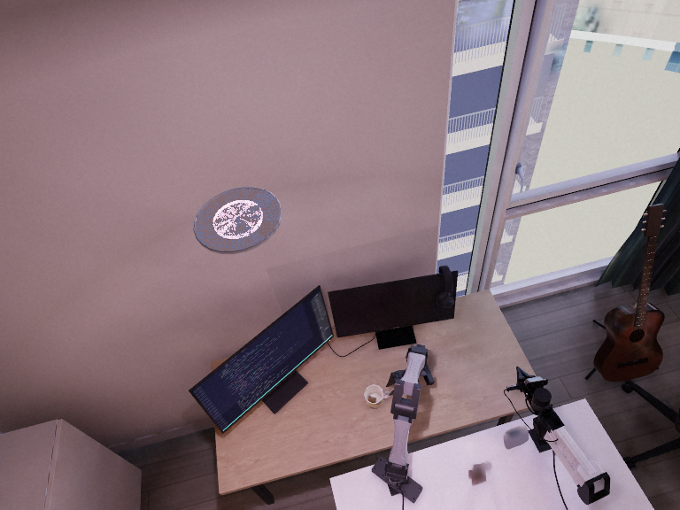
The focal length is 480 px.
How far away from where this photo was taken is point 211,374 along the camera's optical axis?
5.558 feet

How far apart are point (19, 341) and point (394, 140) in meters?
1.632

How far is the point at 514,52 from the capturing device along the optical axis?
1786 millimetres

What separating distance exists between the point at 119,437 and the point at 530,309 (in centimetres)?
260.2

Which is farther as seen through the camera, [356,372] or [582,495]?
[356,372]

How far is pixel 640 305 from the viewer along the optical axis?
97.34 inches

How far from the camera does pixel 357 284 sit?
2.118 meters

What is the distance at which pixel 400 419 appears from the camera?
1694 millimetres

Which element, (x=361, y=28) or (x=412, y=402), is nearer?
(x=361, y=28)

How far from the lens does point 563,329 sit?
2.993 metres

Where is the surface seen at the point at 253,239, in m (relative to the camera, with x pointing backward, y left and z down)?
(-0.437, 0.079, -0.014)

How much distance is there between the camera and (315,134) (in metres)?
1.473

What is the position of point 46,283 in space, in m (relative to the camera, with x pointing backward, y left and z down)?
(-1.684, 1.030, 0.101)

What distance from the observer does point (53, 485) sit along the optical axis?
6.244 feet

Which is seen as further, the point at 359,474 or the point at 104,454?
the point at 104,454

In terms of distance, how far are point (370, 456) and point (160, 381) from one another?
1.194 m

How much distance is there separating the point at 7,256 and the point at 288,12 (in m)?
1.183
